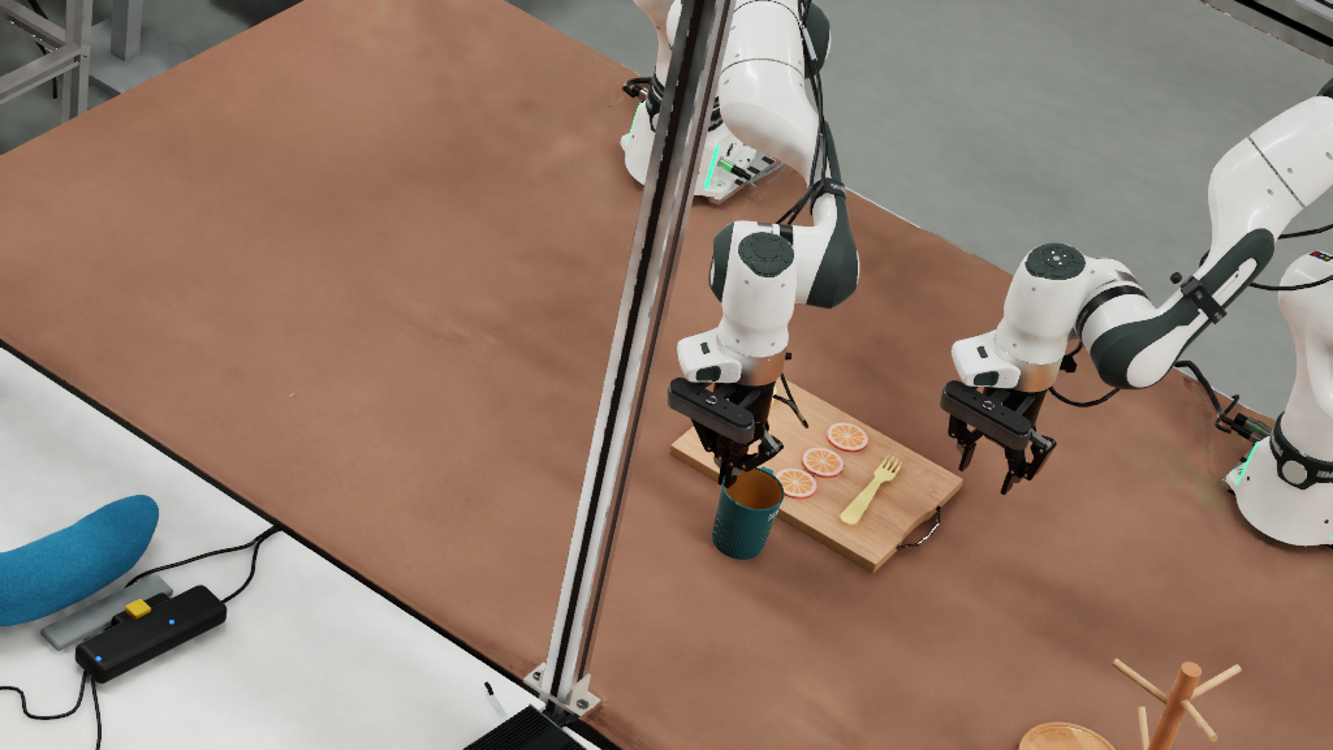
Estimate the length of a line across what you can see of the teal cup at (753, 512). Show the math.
True size ≈ 7.6 cm
Edge pixels: (717, 506), (775, 517)
Size in pixels = √((775 - 717)² + (517 - 506)²) = 59 px
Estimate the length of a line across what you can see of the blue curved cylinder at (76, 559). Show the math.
True size ≈ 8.5 cm
Edge pixels: (62, 529), (92, 594)
Size in pixels = √((92 - 62)² + (594 - 529)²) = 72 px
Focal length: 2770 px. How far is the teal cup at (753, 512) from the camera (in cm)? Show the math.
Depth = focal length × true size / size in pixels = 2770 × 7.6 / 59 = 356.8 cm
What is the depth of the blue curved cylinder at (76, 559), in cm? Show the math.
Depth = focal length × true size / size in pixels = 2770 × 8.5 / 72 = 327.0 cm
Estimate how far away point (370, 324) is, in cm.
382.1
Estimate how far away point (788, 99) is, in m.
3.508
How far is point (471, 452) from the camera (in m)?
3.651
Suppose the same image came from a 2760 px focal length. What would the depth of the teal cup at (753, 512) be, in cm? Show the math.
Depth = focal length × true size / size in pixels = 2760 × 7.6 / 59 = 355.5 cm
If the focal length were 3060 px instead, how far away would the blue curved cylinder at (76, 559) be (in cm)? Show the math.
Depth = focal length × true size / size in pixels = 3060 × 8.5 / 72 = 361.2 cm
